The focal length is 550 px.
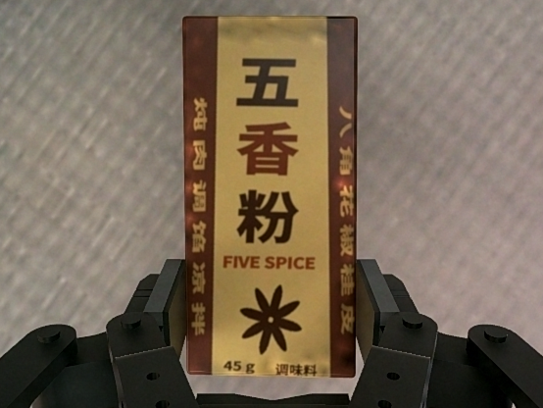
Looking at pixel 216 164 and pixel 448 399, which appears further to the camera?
pixel 216 164

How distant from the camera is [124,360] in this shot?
0.11m

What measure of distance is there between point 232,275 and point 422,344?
6.5cm

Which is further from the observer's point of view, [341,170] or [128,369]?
[341,170]

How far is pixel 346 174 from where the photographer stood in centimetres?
17.2

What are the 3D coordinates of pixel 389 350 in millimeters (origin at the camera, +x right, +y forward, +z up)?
(25, 116, -31)

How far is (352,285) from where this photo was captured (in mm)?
171

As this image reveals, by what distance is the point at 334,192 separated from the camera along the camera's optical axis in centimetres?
17.2

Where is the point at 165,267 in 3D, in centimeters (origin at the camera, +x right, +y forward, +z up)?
(-3.3, 16.8, -1.9)

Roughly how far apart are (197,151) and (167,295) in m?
0.05

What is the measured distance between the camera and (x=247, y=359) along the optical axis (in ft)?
0.56

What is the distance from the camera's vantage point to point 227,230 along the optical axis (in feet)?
0.56

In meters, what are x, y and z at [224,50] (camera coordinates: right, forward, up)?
(-0.015, 0.173, 0.049)

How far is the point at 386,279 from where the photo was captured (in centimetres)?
17.0

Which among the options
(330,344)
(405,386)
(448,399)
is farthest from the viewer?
(330,344)

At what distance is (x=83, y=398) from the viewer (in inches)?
5.13

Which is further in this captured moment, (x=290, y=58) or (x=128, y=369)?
(x=290, y=58)

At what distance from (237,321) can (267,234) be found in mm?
28

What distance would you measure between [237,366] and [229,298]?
0.82 inches

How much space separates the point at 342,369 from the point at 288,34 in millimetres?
106

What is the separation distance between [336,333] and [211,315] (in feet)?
0.13

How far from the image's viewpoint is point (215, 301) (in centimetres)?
17.0

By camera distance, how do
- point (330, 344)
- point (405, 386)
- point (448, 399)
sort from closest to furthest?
point (405, 386) → point (448, 399) → point (330, 344)
